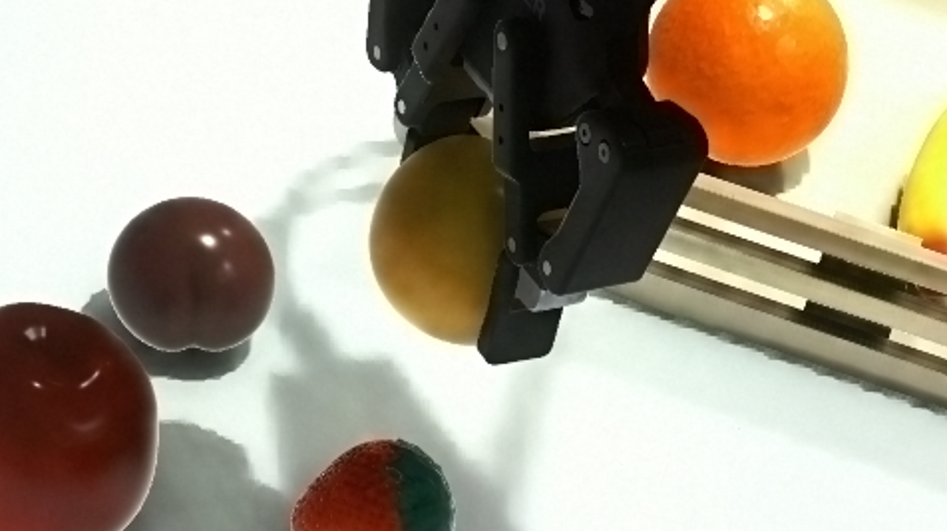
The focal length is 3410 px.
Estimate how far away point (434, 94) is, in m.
0.947
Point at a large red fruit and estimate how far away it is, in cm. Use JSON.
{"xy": [4, 430], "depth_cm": 97.3}
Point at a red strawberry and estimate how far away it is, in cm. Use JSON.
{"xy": [412, 516], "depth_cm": 101.2}
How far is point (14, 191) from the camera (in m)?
1.156
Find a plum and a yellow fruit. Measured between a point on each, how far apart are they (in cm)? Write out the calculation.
Plum: at (203, 249), depth ≈ 107.4 cm
Yellow fruit: at (440, 287), depth ≈ 93.8 cm
Gap across the image ≈ 7.1 cm
Depth gap = 107.4 − 93.8 = 13.6 cm
Distance = √(gap across the image² + depth gap²) = √(7.1² + 13.6²) = 15.3 cm
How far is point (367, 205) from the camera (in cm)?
118.2
